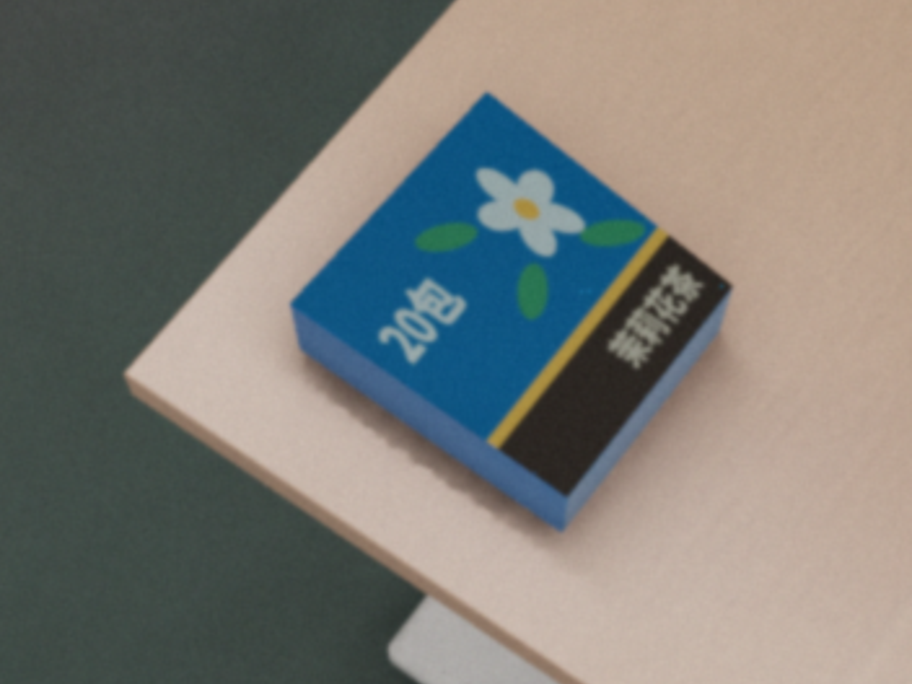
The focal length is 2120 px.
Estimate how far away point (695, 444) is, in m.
0.91
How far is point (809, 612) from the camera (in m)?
0.89
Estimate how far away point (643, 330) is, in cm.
86.5
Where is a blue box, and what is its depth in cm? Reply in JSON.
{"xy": [553, 351], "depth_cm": 86.2}
